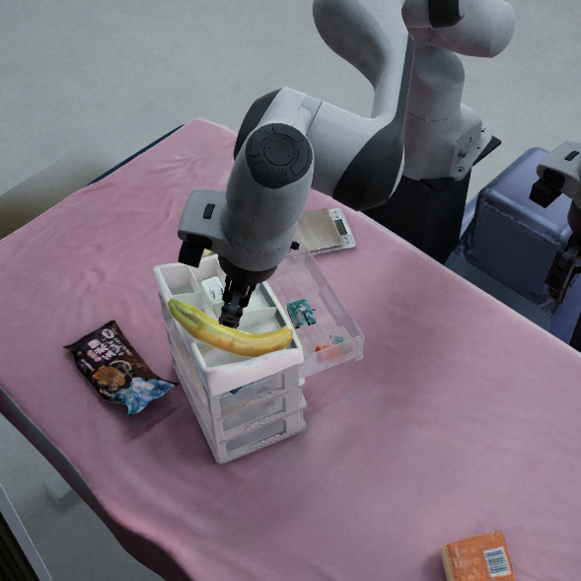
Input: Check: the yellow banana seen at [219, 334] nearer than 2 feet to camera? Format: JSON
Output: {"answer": false}
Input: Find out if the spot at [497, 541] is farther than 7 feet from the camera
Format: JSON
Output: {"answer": false}
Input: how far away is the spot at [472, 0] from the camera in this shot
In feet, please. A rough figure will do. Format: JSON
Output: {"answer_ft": 5}
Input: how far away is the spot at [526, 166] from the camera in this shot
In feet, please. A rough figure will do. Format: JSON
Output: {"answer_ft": 6}
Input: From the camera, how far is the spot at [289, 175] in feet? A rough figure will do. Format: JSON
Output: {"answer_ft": 3}
